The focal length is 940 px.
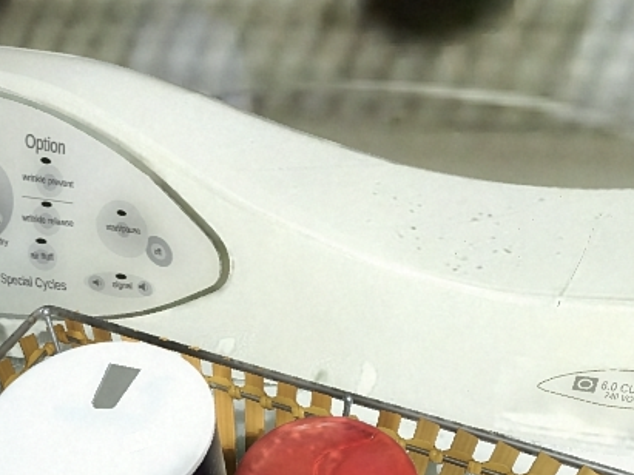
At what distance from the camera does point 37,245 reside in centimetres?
54.0

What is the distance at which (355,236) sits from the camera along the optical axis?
20.17 inches

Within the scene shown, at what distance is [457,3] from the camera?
2.469 feet

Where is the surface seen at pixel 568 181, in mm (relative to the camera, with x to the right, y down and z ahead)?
(216, -47, 831)

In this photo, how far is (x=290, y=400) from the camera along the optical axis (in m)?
0.409

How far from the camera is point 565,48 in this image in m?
0.759

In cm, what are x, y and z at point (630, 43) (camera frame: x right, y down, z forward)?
(23.9, -14.7, 74.9)

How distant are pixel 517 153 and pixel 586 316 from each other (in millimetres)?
359

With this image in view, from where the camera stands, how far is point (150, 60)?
83.0cm

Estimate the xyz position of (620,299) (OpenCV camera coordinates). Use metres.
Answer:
(0.152, 0.032, 0.479)

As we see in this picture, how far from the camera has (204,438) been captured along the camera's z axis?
320 millimetres

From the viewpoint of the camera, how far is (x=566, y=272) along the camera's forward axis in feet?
1.634

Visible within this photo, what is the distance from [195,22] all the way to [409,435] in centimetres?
43.8

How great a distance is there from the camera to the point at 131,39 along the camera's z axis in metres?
0.820

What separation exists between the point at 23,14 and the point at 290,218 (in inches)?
17.07
